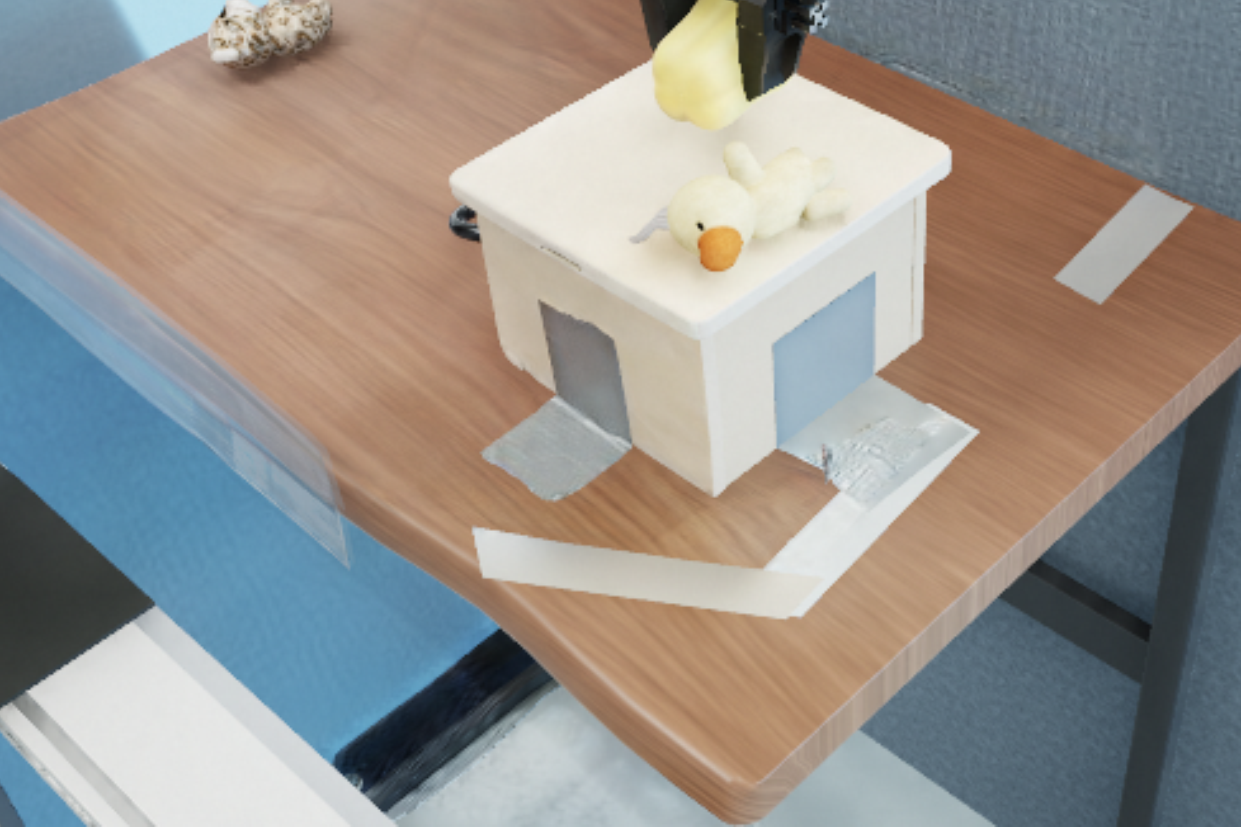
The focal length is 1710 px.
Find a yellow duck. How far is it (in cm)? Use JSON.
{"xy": [696, 216], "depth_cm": 63.0}
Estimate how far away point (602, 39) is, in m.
0.98
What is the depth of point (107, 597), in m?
0.66
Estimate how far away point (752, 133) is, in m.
0.72
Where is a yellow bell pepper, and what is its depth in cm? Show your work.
Location: (699, 41)
Endpoints: (675, 25), (740, 114)
Size in pixels = sqrt((740 - 675)^2 + (114 - 25)^2) = 110 px
True size ≈ 4.4 cm
Distance from the camera = focal length * true size / size in pixels = 1710 * 4.4 / 110 = 68.4 cm
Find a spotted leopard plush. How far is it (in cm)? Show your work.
Location: (237, 41)
Endpoints: (208, 39), (332, 14)
Size in pixels = sqrt((332 - 208)^2 + (39 - 14)^2) = 126 px
True size ≈ 7.1 cm
Distance from the camera = focal length * true size / size in pixels = 1710 * 7.1 / 126 = 96.4 cm
